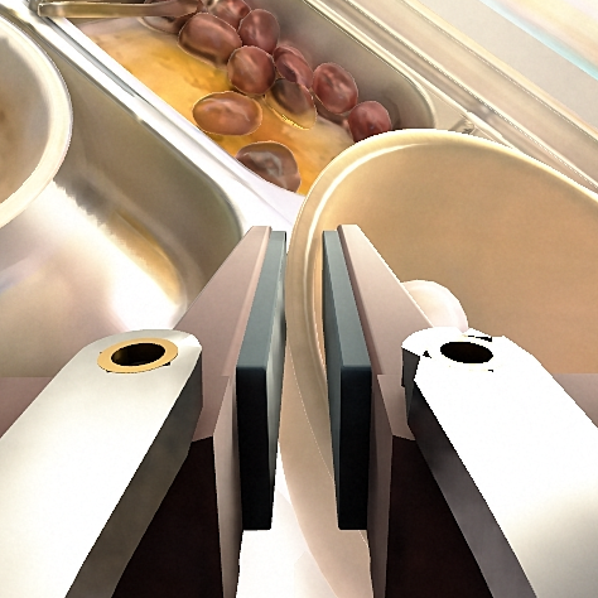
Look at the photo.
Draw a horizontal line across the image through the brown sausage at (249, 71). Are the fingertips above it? No.
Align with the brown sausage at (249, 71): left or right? Should be left.
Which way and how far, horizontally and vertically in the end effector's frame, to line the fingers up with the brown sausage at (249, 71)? It's 0.050m to the left and 0.061m up.
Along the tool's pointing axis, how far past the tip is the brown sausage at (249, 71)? Approx. 0.401m.
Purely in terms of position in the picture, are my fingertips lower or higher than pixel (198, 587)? In the picture, the fingertips appear higher than pixel (198, 587).
